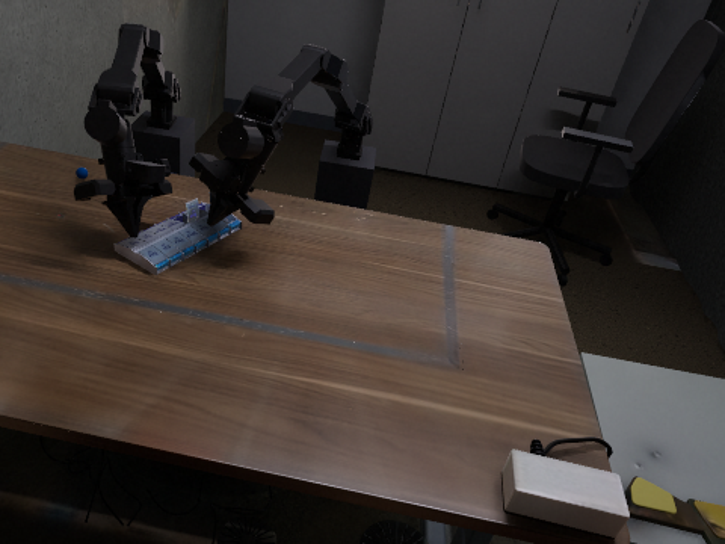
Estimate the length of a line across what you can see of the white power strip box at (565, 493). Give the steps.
Real span ~ 7.7 cm
Edge pixels: (557, 525), (573, 464)
Span in pixels = sqrt((573 - 557)**2 + (525 - 464)**2) = 63 px
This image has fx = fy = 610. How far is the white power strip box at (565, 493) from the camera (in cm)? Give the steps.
Depth = focal length * real span / span in pixels = 610 * 7.7 / 63 = 74.6 cm
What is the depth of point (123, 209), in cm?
108.1
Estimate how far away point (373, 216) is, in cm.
133.4
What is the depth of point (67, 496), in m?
1.642
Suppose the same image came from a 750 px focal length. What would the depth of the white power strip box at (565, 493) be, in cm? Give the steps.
Depth = focal length * real span / span in pixels = 750 * 7.7 / 63 = 91.7 cm
